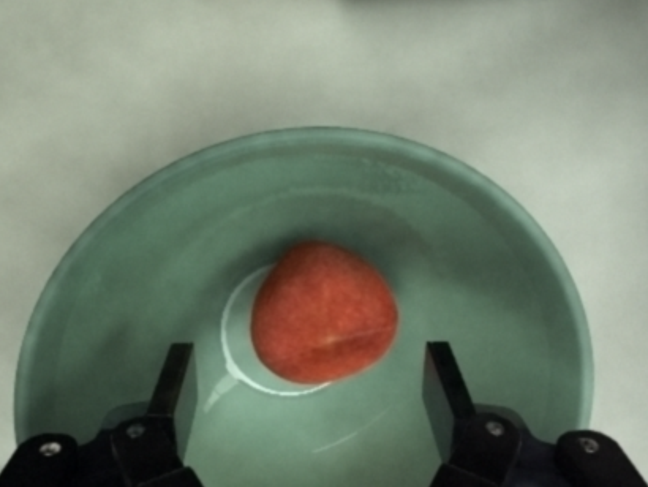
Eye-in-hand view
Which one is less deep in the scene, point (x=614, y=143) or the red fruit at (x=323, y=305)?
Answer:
red fruit at (x=323, y=305)
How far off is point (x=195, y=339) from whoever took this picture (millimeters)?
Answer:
240
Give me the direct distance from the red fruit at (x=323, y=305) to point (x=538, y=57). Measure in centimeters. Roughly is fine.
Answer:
14
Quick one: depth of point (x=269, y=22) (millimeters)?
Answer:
232
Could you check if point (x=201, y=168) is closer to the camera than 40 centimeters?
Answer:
Yes
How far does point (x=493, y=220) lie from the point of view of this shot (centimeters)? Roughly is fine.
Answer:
18
